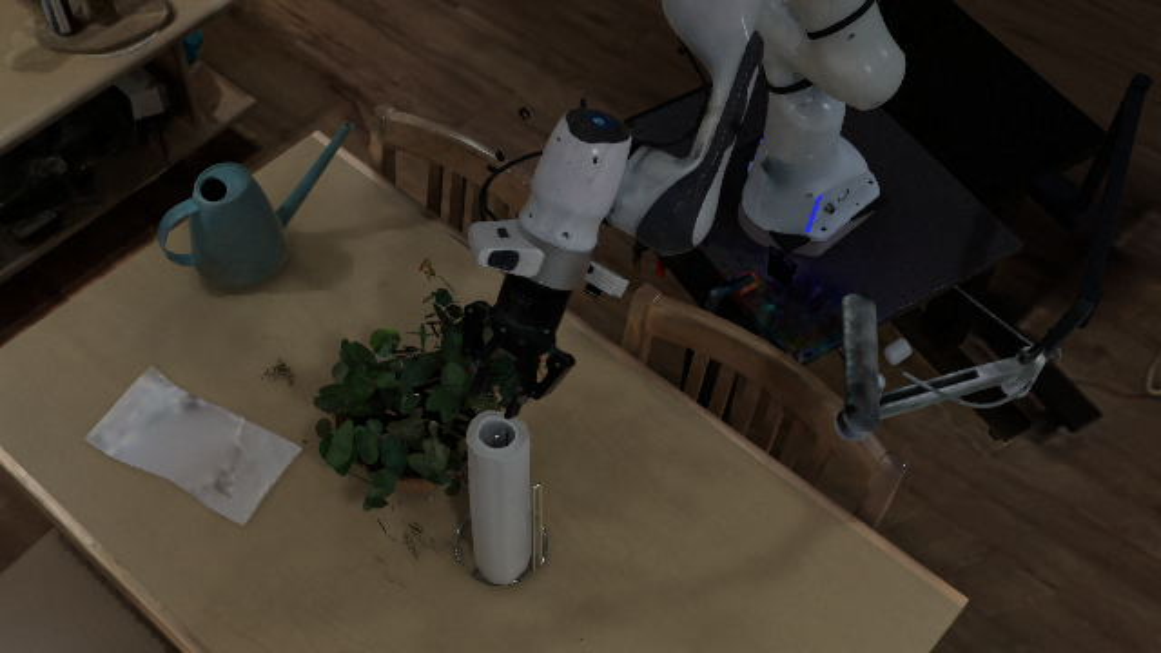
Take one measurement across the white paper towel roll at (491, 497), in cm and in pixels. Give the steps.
Real size ~ 7.5 cm
Opposite edges: (469, 498), (529, 497)
Apparent size = sqrt((529 - 469)**2 + (498 - 497)**2) = 60 px
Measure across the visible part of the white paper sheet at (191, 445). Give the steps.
Real size ~ 13.4 cm
Opposite edges: (172, 482), (214, 404)
Apparent size = sqrt((214 - 172)**2 + (482 - 404)**2) = 89 px
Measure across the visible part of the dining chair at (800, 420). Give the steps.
Real size ~ 46.6 cm
Opposite edges: (633, 300), (895, 489)
Apparent size = sqrt((895 - 633)**2 + (489 - 300)**2) = 323 px
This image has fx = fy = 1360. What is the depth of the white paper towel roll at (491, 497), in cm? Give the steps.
Depth = focal length * real size / apparent size = 1360 * 7.5 / 60 = 170.0 cm
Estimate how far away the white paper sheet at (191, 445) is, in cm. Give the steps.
Depth = focal length * real size / apparent size = 1360 * 13.4 / 89 = 204.8 cm
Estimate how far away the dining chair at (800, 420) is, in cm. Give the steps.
Depth = focal length * real size / apparent size = 1360 * 46.6 / 323 = 196.2 cm
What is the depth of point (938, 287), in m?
2.10
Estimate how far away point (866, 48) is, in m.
1.79
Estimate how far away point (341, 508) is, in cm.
188.8
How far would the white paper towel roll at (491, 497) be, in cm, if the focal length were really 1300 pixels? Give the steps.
Depth = focal length * real size / apparent size = 1300 * 7.5 / 60 = 162.5 cm
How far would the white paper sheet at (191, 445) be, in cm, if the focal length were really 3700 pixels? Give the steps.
Depth = focal length * real size / apparent size = 3700 * 13.4 / 89 = 557.1 cm
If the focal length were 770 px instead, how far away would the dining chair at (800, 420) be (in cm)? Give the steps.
Depth = focal length * real size / apparent size = 770 * 46.6 / 323 = 111.1 cm
